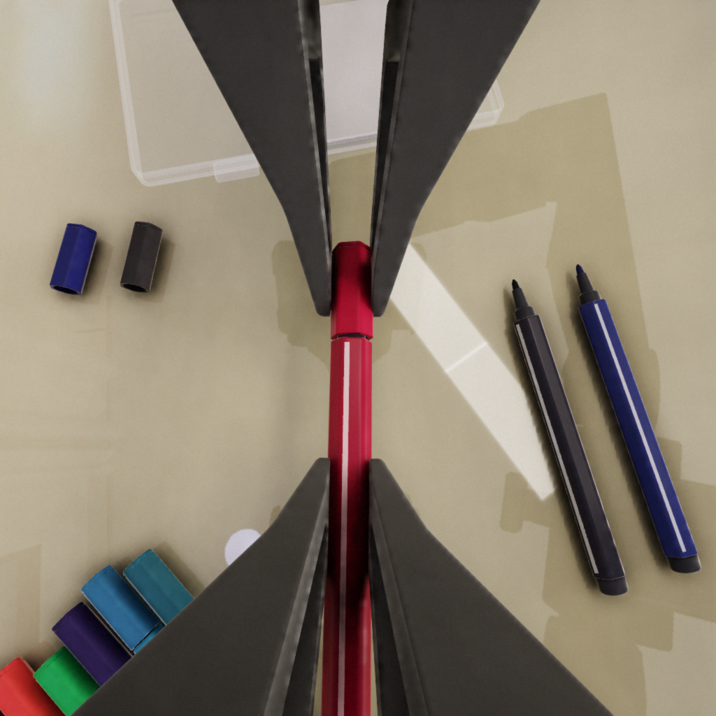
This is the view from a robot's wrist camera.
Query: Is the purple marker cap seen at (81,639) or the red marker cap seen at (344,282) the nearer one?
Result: the red marker cap
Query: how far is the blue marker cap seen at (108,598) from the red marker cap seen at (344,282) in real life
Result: around 12.9cm
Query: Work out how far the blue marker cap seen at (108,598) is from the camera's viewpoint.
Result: around 13.8cm
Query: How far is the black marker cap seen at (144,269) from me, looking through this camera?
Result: around 16.4cm
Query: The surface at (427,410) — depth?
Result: around 16.5cm
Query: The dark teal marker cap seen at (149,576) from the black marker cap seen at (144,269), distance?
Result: around 11.1cm
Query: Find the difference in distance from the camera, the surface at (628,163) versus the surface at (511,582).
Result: around 3.8cm
